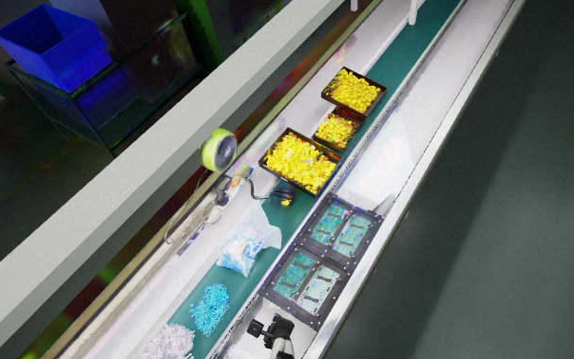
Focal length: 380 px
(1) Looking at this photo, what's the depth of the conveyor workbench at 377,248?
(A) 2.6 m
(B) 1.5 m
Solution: (B) 1.5 m
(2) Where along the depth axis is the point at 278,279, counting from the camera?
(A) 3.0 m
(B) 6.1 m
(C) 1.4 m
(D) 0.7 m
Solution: (C) 1.4 m
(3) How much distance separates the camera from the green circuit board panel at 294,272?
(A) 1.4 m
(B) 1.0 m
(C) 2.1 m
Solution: (A) 1.4 m
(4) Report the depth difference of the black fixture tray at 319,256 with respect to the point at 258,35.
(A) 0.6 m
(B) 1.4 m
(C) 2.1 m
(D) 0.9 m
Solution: (A) 0.6 m
